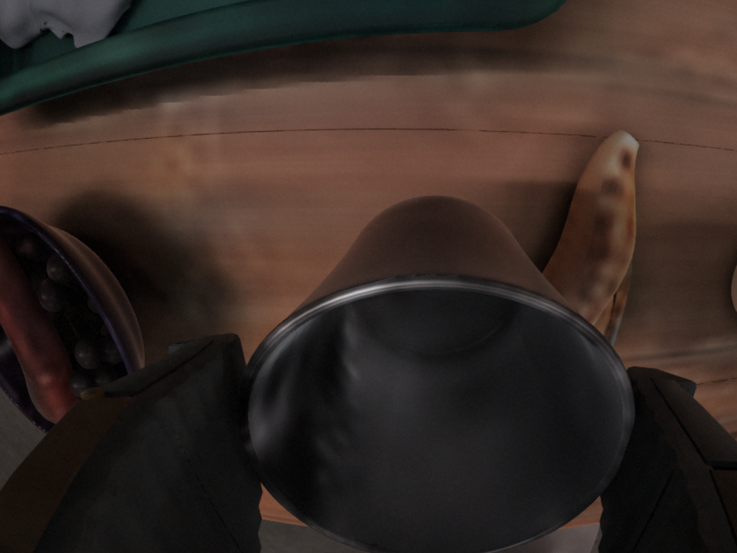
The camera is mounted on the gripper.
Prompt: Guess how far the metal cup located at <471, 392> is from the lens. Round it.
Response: 13 centimetres

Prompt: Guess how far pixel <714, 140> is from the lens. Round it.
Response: 17 centimetres

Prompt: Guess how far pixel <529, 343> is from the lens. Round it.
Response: 12 centimetres

